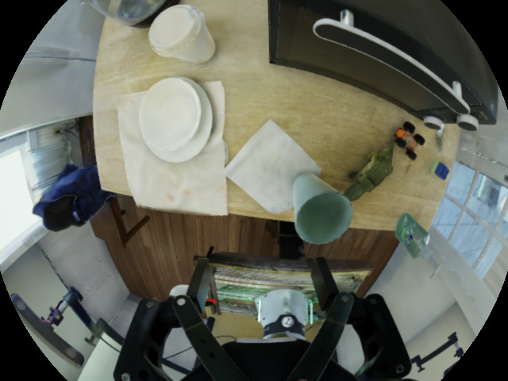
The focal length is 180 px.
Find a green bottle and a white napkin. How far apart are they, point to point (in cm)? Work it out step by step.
Green bottle: pixel (413, 240), depth ≈ 29.8 cm
White napkin: pixel (277, 156), depth ≈ 34.3 cm
Offset in the image plane ≈ 36.6 cm
Depth offset = 34.3 - 29.8 = 4.5 cm
Total distance = sqrt(offset in the image plane^2 + depth offset^2) = sqrt(36.6^2 + 4.5^2) = 36.9 cm
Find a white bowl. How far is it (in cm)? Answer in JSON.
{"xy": [172, 102], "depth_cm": 31.3}
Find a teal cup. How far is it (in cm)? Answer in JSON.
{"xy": [311, 217], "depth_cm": 31.5}
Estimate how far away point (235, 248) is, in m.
1.603
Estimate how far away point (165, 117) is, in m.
0.325
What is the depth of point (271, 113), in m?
0.316
